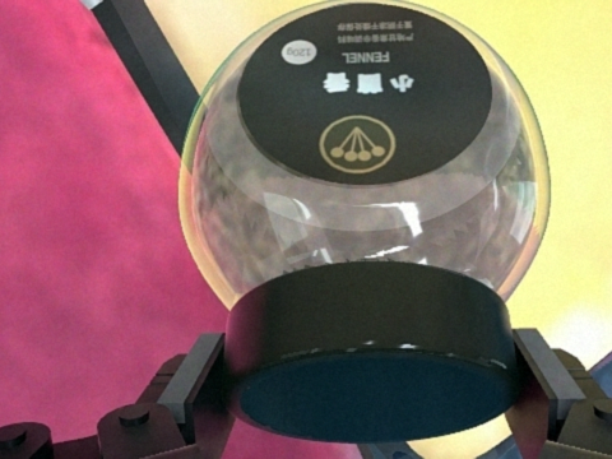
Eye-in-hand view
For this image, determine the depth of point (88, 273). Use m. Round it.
0.23 m
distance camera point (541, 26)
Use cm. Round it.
28 cm
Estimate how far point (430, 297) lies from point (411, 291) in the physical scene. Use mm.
4 mm
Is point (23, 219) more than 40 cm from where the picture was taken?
No
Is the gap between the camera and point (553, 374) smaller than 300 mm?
Yes
